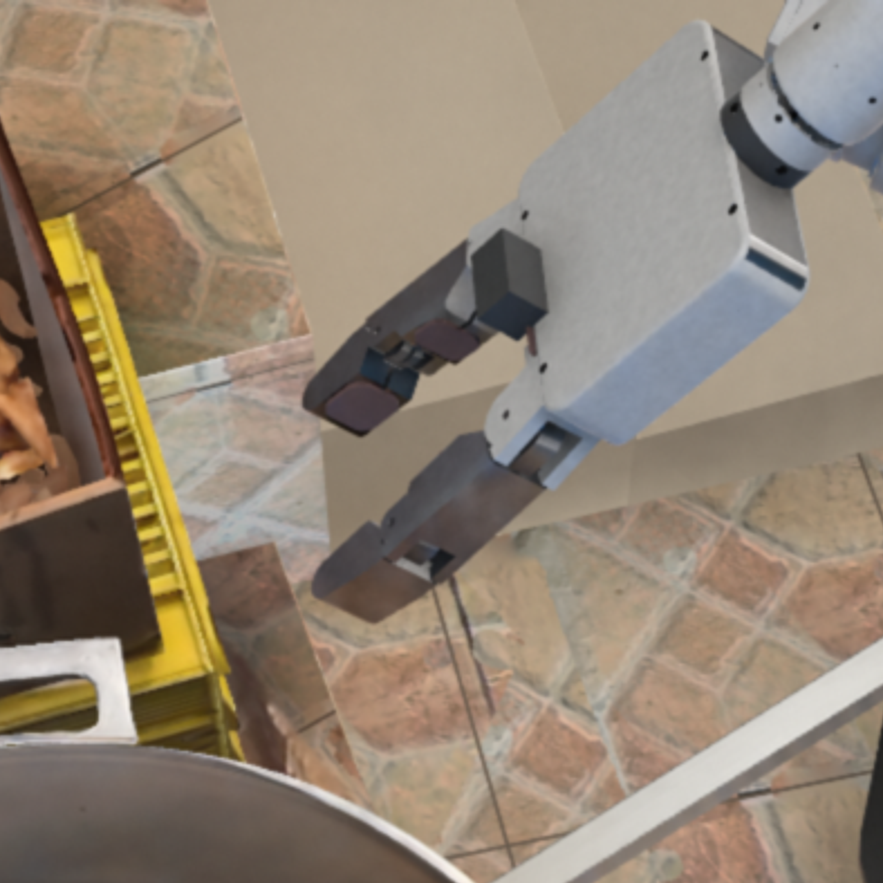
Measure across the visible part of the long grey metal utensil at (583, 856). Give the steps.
True span ≈ 2.7 cm
Edges: (569, 833), (598, 880)
Span in the image = √((598 − 569)² + (880 − 833)²) = 55 px
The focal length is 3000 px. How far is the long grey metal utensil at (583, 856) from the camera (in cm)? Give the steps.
Distance from the camera = focal length × true span / span in the image = 3000 × 2.7 / 55 = 147.3 cm
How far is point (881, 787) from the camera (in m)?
2.057
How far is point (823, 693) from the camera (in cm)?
145.0
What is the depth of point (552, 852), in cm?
143.4
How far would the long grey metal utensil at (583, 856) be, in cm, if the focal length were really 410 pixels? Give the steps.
Distance from the camera = focal length × true span / span in the image = 410 × 2.7 / 55 = 20.1 cm
